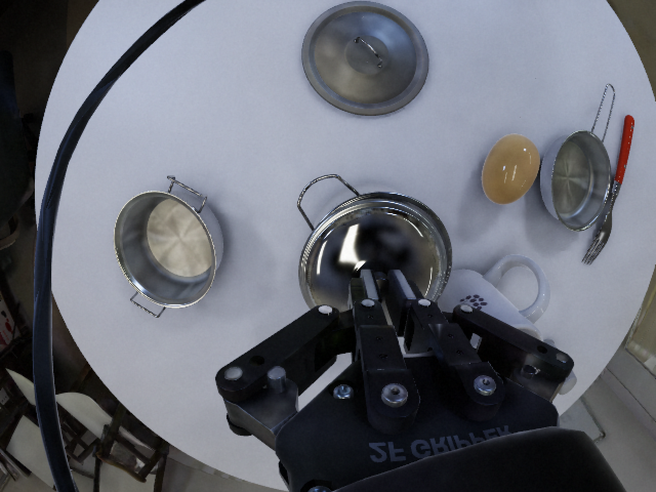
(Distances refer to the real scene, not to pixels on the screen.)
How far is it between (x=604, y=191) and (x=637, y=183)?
0.382 feet

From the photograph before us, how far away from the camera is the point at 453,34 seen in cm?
18.4

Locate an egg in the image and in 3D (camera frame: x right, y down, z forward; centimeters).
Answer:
(518,153), at (14.2, -6.9, 17.9)

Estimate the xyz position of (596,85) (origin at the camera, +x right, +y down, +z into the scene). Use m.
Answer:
(0.291, -0.174, 0.186)

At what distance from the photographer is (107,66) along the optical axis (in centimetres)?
18.4

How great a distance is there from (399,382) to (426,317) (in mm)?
49

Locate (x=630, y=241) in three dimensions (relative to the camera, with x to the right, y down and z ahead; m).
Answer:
(0.415, -0.006, 0.246)

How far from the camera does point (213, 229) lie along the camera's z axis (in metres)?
0.220

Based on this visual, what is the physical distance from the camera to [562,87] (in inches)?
7.56

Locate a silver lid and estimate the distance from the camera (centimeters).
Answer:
(392, 56), 19.1 centimeters

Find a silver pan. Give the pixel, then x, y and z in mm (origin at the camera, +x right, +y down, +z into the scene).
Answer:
[566, 162], at (239, -84, 216)

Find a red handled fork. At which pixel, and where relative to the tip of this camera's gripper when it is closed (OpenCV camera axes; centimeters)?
[603, 237], offset (28.8, -3.3, 6.4)

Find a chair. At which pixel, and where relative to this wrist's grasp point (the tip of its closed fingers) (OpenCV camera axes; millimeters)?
(27, 381), offset (-1658, 713, 678)

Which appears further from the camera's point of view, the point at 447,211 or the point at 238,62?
the point at 447,211

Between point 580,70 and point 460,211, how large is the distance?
219 millimetres

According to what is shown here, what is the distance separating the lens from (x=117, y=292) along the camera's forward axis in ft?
0.860

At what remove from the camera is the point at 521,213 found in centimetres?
23.6

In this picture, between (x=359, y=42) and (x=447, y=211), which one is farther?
(x=447, y=211)

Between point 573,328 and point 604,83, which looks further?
point 573,328

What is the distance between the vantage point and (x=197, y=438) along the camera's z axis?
0.347 m

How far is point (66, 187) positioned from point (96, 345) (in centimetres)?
21.2

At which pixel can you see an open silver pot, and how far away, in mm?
(164,264), 250 mm

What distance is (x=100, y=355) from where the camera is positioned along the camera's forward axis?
0.972ft
